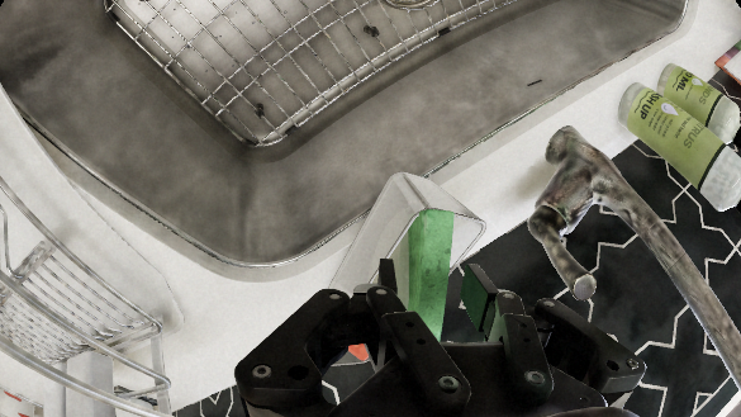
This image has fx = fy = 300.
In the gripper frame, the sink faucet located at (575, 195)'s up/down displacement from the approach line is 0.040 meters up.
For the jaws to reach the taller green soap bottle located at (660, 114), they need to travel 0.273 meters right, 0.138 meters up and 0.080 meters forward.
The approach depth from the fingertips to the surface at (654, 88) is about 0.144 meters.
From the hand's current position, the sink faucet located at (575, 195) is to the right.
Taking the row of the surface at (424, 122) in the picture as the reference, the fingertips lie below it.
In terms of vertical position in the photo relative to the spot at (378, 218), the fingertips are further down.
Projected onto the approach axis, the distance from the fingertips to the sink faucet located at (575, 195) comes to 0.069 meters.
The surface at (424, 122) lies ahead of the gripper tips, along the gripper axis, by 0.186 meters.
